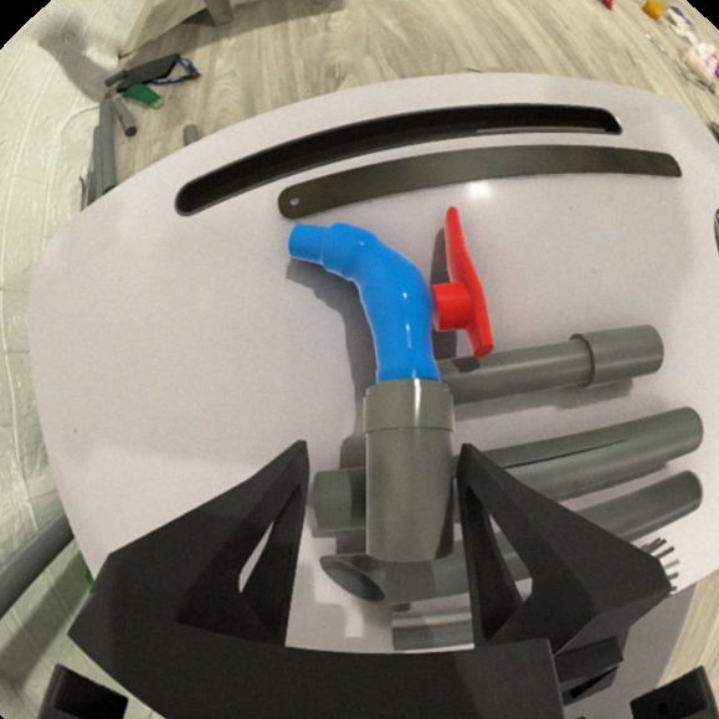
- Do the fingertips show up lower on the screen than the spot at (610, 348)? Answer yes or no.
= Yes.
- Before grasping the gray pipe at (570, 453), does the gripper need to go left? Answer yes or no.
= No.
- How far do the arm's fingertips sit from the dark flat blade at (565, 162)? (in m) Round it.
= 0.19
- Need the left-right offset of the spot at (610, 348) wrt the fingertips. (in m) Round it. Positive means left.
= -0.10
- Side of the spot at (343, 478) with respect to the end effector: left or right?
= left
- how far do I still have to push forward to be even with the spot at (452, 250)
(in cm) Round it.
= 6
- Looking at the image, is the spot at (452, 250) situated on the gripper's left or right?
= right
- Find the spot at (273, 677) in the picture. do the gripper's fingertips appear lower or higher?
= Higher.
